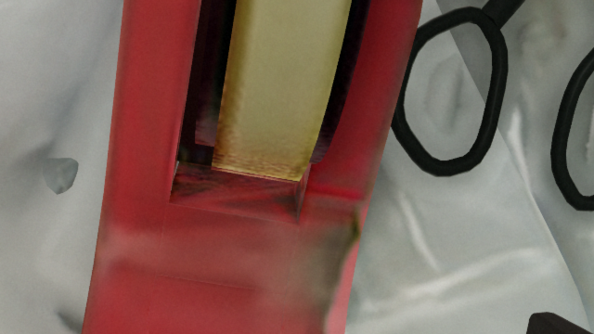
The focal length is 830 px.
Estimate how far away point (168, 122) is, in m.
0.178
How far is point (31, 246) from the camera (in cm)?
24.0
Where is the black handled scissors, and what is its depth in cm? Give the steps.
Pixel: (504, 9)
Edges: (432, 175), (471, 5)
Apparent size = √((471 - 432)² + (175 - 5)²) = 174 px
Real size ≈ 4.8 cm
Distance = focal length × real size / apparent size = 830 × 4.8 / 174 = 22.9 cm
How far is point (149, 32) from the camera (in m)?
0.165
